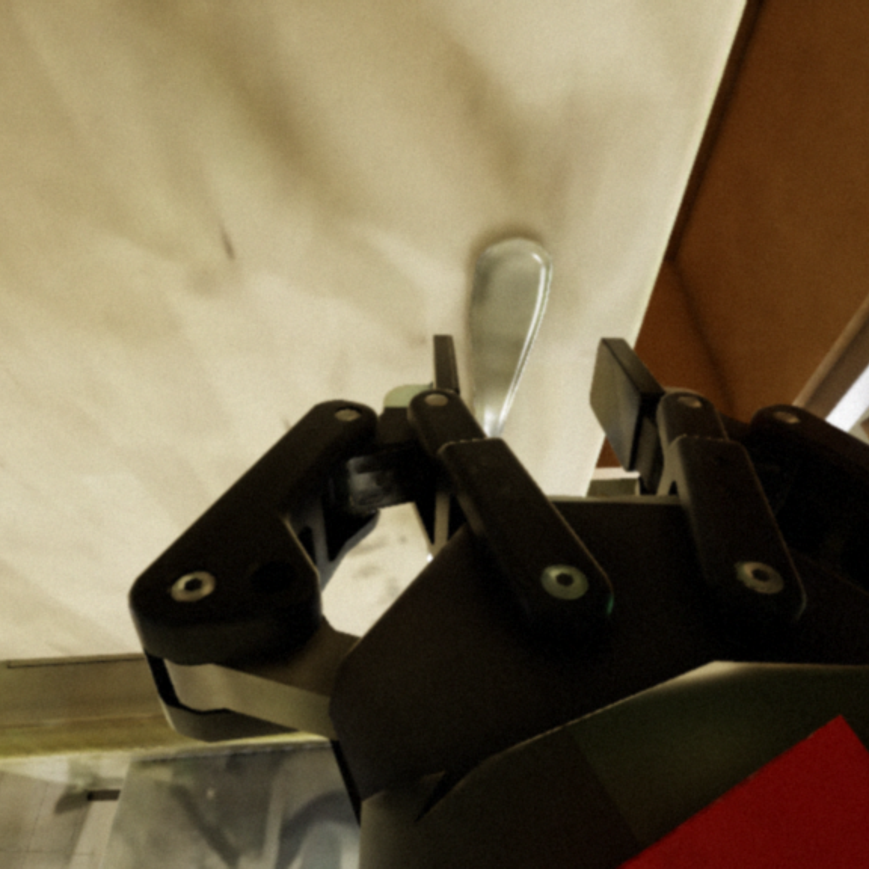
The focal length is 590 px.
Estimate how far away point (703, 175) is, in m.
0.393
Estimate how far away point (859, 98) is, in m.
0.245
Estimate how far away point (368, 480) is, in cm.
11.8
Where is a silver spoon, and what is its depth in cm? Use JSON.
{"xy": [521, 308], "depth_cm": 16.9}
